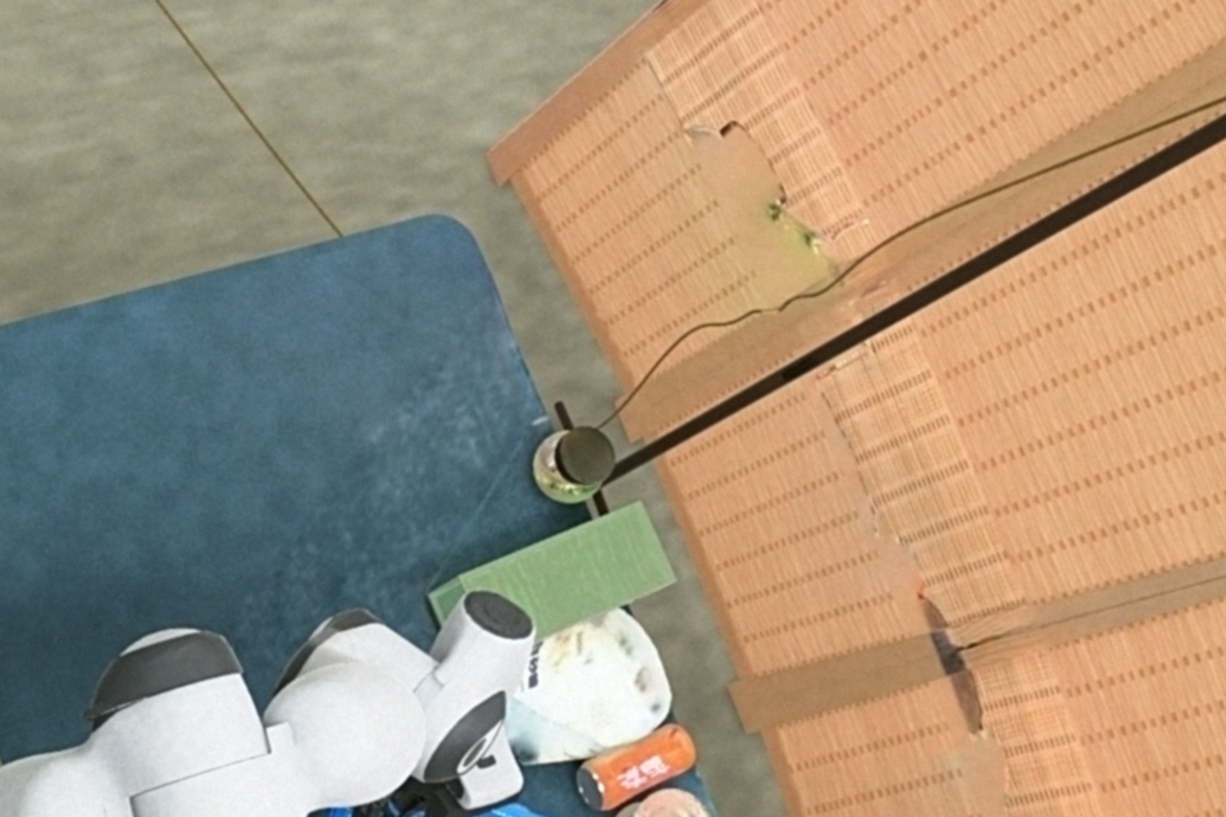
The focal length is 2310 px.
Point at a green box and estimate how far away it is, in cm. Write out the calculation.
Position in the image: (606, 553)
Edges: (534, 544), (569, 629)
Size in the image = √((569 - 534)² + (629 - 544)²) = 92 px
Actual size ≈ 9.8 cm
Distance = focal length × actual size / size in the image = 2310 × 9.8 / 92 = 246.1 cm
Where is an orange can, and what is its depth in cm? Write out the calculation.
Position in the image: (658, 756)
Edges: (581, 793), (689, 739)
Size in the image = √((689 - 581)² + (793 - 739)²) = 121 px
Actual size ≈ 13.2 cm
Distance = focal length × actual size / size in the image = 2310 × 13.2 / 121 = 252.0 cm
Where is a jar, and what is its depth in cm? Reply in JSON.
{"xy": [555, 485], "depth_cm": 258.4}
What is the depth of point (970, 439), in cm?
283.8
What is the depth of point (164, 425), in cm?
246.7
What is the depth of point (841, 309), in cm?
298.9
